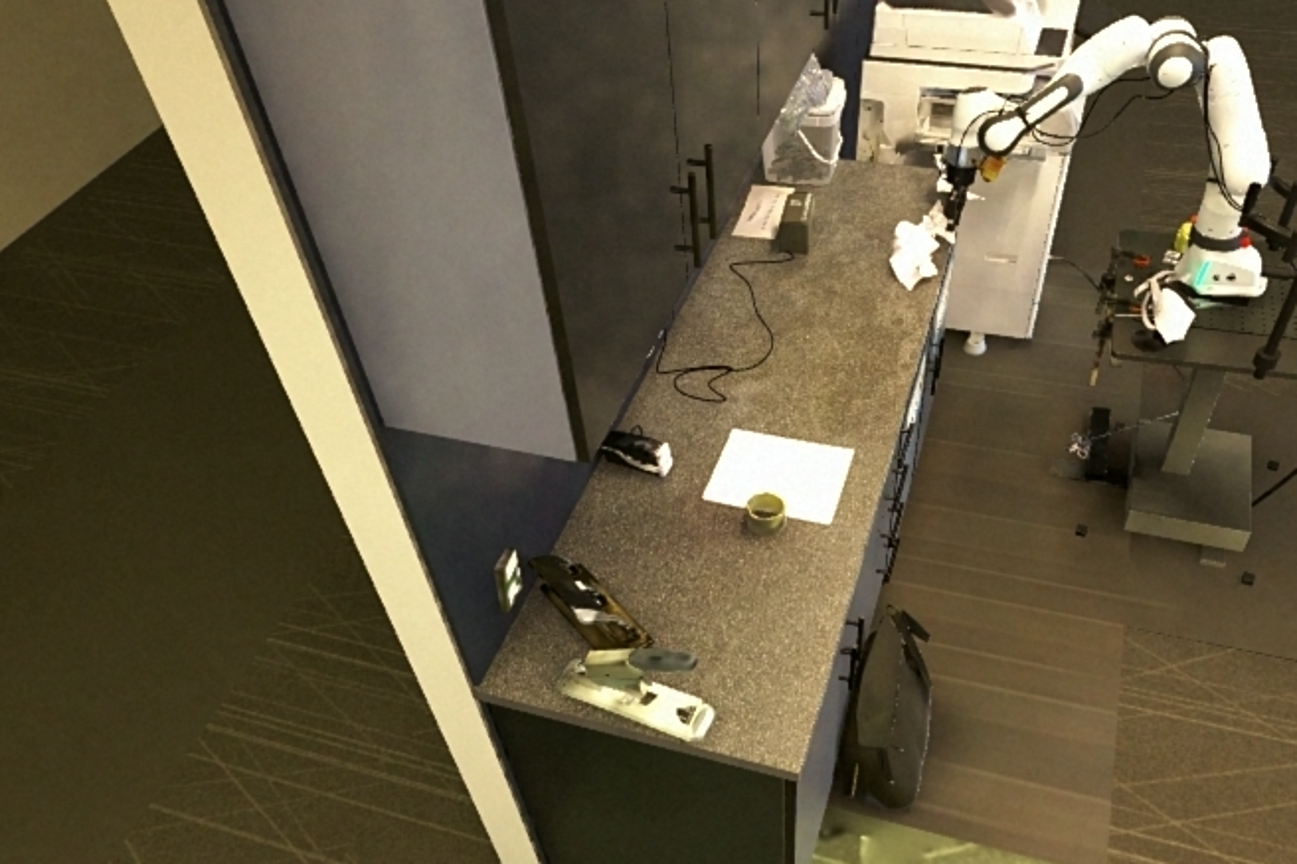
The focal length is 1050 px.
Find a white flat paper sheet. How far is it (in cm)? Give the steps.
Position in the image: (781, 467)
Edges: (718, 462), (842, 487)
Span in pixels = √((842 - 718)² + (487 - 462)²) = 126 px
True span ≈ 28.3 cm
Depth = focal length · true span / span in pixels = 1050 · 28.3 / 126 = 235.8 cm
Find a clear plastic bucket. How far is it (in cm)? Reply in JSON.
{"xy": [813, 165], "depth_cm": 304.8}
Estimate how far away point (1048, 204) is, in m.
3.436
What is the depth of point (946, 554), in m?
3.248
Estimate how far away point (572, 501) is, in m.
2.267
